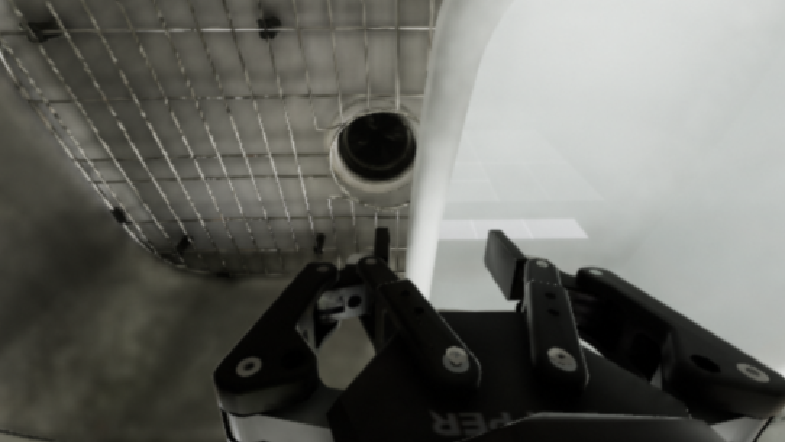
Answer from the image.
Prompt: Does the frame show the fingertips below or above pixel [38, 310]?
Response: The fingertips appear above pixel [38, 310] in the frame.

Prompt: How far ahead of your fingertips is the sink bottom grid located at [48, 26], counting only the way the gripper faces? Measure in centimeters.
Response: It's 14.2 centimeters.

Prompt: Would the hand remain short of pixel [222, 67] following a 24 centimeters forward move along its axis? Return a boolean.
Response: false

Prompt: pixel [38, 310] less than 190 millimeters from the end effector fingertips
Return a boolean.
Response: false

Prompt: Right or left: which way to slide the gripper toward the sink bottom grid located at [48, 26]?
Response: Left, as far as I can tell.

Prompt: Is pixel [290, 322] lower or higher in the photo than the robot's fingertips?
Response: Pixel [290, 322] is lower in the photo.

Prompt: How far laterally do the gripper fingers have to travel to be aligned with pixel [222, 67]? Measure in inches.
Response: Should be 7.2 inches to the left.

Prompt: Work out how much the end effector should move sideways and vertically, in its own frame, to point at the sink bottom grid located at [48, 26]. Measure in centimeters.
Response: You'd move 30.9 centimeters to the left and 13.3 centimeters up.

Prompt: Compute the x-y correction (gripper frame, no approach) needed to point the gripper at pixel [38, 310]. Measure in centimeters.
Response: The sideways and vertical offset from the gripper's axis to pixel [38, 310] is 38.5 centimeters to the left and 12.5 centimeters down.

